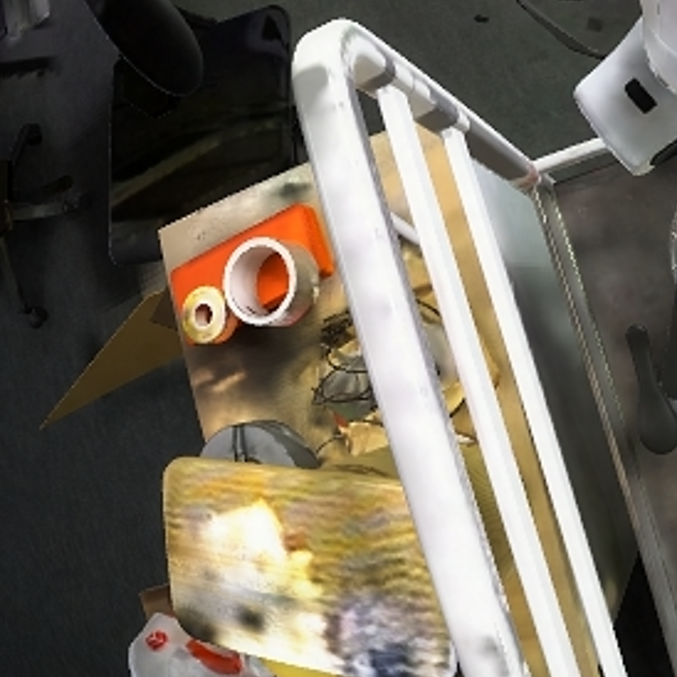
What is the depth value of the surface at (497,297)? I need it in inches. Just the number.
Answer:
18.3
What distance separates the surface at (231,478) from the camera? I need it in inches. Just the number.
Answer:
22.1
Looking at this photo, what's the depth of the surface at (517,361)? I need it in inches. Just the number.
Answer:
18.1
Figure out whether the surface at (302,559) or the surface at (450,305) is nearer the camera.
Answer:
surface at (450,305)
how far between the surface at (171,186) and the surface at (517,361)
I need it in inches. Just the number.
Answer:
47.8
Determine whether the surface at (285,609) is positioned farther from the camera than the surface at (171,186).
Answer:
no
If you measured straight from the surface at (302,559) to the surface at (231,478) with a ruler, what would you get? I need it in inches. Just the number.
Answer:
3.2
